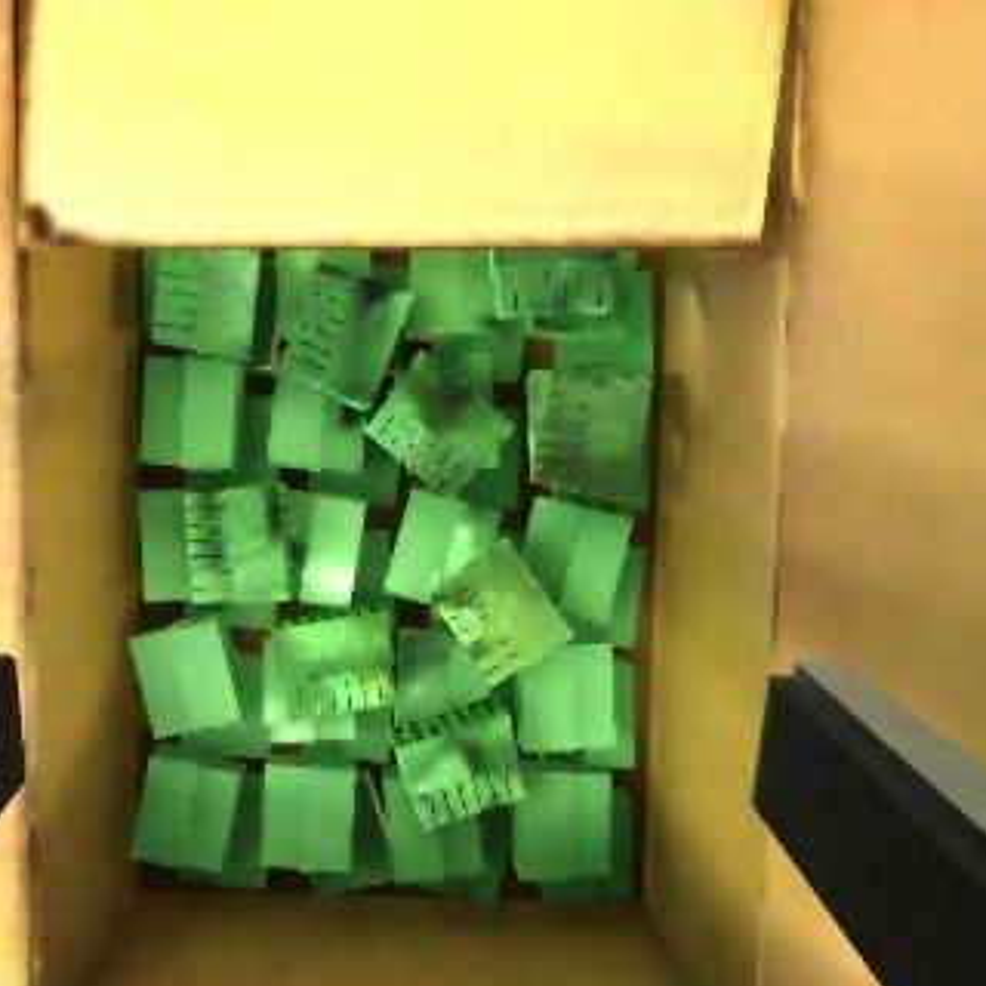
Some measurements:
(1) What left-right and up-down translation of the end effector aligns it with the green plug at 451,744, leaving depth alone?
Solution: right: 1.4 centimeters; down: 5.6 centimeters
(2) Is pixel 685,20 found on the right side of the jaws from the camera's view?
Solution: yes
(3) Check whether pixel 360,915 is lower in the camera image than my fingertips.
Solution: yes
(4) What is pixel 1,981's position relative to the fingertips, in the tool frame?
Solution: left: 7.0 centimeters; down: 8.4 centimeters; forward: 6.7 centimeters
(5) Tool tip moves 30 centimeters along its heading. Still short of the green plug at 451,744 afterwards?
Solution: no
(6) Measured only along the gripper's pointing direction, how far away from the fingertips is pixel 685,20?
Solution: about 9.9 centimeters
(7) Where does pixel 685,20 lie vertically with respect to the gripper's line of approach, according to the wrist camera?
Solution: up: 8.1 centimeters
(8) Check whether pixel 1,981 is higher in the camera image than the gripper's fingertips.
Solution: no
